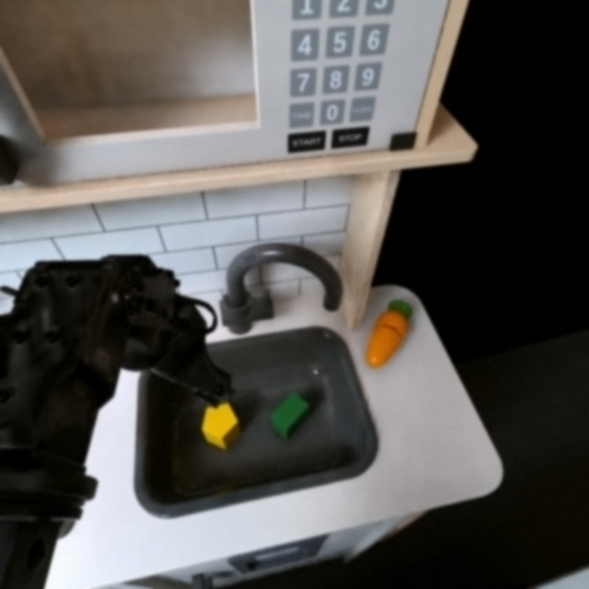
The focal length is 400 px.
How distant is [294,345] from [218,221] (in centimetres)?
18.3

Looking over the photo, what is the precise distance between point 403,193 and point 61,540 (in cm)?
143.4

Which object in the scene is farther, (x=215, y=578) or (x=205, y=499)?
(x=215, y=578)

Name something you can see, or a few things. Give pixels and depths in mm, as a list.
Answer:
- orange carrot [386,331]: 455 mm
- green block [293,418]: 451 mm
- tap spout [278,254]: 384 mm
- yellow block [213,426]: 442 mm

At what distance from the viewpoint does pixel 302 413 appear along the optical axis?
45.6 cm

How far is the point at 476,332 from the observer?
116.1 cm

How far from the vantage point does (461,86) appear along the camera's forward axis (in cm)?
115.3

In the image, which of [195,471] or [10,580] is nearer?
[10,580]

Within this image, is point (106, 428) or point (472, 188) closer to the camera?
point (106, 428)

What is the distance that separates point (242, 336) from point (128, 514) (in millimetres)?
215

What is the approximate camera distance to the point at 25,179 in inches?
9.16

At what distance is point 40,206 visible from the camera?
23.9 cm

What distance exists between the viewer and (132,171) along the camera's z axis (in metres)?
0.243

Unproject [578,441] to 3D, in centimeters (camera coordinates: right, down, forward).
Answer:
(69.7, 36.0, 97.5)

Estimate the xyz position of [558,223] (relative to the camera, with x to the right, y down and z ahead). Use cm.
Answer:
(97.3, -26.3, 146.5)

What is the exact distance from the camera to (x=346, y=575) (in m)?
0.800

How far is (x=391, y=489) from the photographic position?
385 mm

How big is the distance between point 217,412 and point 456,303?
38.49 inches
